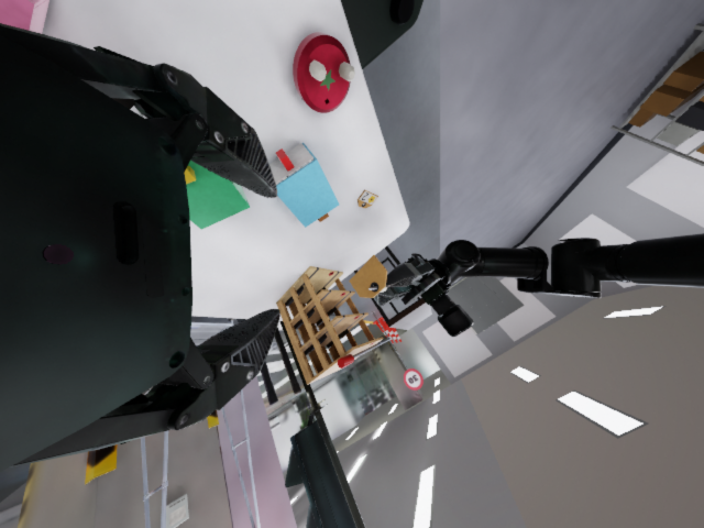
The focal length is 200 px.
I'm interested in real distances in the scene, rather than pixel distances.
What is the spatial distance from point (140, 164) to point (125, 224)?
1.7 cm

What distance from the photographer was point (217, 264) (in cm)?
42.0

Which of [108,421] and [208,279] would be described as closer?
[108,421]

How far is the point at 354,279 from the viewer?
0.28 m

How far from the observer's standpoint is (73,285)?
0.147 feet

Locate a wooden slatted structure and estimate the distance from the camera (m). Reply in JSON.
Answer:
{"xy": [306, 317], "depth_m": 0.569}

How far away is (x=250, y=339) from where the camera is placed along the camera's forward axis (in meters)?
0.13

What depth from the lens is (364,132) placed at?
361 millimetres

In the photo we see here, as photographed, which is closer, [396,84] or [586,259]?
[586,259]

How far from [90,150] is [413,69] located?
149.8 centimetres

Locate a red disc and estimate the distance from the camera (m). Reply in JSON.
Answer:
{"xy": [339, 87], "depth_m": 0.266}

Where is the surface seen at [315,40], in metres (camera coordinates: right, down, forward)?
(-0.041, -0.247, 0.225)

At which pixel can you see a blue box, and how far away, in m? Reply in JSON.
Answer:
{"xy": [312, 197], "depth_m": 0.344}

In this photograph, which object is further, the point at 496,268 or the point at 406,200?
the point at 406,200

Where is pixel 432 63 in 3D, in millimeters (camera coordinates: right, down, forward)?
(441, -1095, 1109)

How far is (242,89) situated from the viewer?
0.24 meters

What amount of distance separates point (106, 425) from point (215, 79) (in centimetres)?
31.0

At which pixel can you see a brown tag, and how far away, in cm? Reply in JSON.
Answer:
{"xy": [361, 282], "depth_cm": 27.8}

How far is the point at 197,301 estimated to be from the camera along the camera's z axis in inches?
18.66

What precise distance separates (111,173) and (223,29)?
268mm

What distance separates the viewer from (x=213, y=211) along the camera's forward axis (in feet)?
0.92
